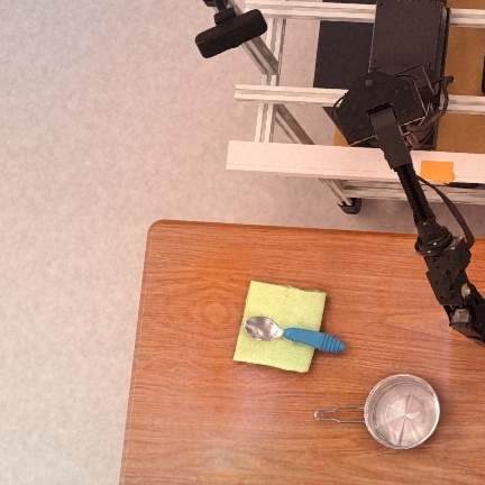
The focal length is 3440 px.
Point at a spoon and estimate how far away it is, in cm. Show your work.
Position in the image: (262, 332)
Endpoints: (243, 325), (341, 341)
Size in the image = sqrt((341 - 243)**2 + (341 - 325)**2) = 99 px
True size ~ 13.3 cm
Depth = focal length * true size / size in the image = 3440 * 13.3 / 99 = 462.1 cm
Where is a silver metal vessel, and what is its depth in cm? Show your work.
Position in the image: (396, 421)
Endpoints: (369, 392), (395, 448)
Size in the image = sqrt((395 - 369)**2 + (448 - 392)**2) = 62 px
True size ~ 8.2 cm
Depth = focal length * true size / size in the image = 3440 * 8.2 / 62 = 455.0 cm
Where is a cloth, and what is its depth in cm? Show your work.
Position in the image: (303, 307)
Endpoints: (272, 365), (287, 285)
Size in the image = sqrt((287 - 272)**2 + (365 - 285)**2) = 81 px
True size ~ 11.0 cm
Depth = focal length * true size / size in the image = 3440 * 11.0 / 81 = 467.2 cm
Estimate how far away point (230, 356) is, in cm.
455.3
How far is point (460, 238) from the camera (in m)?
4.274
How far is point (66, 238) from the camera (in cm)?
530.6
